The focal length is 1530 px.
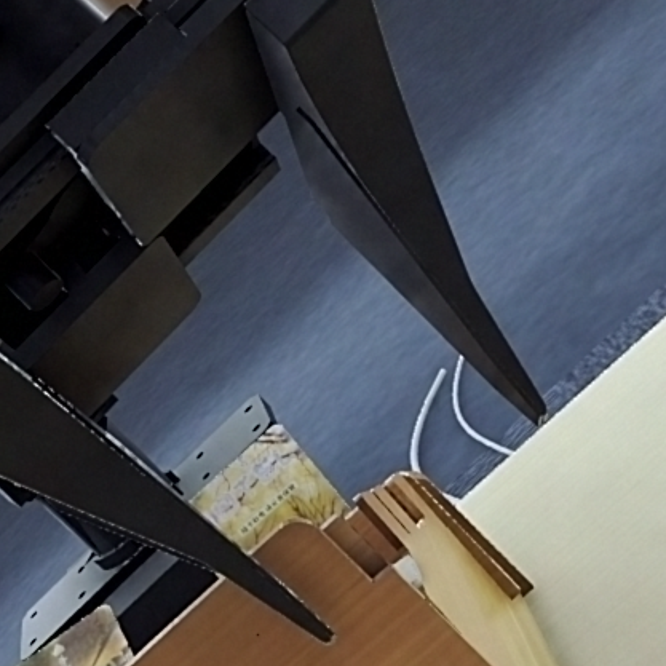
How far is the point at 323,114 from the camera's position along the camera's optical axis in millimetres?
293

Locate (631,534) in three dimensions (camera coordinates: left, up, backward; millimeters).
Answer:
(-106, -71, -543)

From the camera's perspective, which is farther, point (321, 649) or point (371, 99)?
point (321, 649)

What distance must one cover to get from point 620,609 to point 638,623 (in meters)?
0.014

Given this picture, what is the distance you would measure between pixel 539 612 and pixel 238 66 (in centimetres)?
31.0

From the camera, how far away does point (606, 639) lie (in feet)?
1.658

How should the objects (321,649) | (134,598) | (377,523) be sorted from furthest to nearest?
(134,598)
(377,523)
(321,649)

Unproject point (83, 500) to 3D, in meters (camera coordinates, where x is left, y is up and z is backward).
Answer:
(0.049, -0.033, -0.301)

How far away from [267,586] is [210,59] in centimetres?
11.2

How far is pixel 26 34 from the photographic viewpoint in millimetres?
306

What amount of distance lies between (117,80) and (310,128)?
45 millimetres

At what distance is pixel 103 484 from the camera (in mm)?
301

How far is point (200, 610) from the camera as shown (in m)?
0.388

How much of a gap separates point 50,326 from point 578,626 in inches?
10.62

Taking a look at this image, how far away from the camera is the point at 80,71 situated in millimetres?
276

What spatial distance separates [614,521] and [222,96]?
1.019ft

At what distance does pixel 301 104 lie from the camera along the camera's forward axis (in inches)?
11.81

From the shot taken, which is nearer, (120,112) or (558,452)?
(120,112)

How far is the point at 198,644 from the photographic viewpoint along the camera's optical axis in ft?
1.280

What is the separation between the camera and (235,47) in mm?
286

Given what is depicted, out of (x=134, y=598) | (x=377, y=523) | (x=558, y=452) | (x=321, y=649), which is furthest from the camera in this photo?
(x=134, y=598)

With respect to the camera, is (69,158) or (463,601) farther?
(463,601)

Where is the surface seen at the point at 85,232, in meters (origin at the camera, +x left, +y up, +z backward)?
(0.053, 0.022, -0.328)
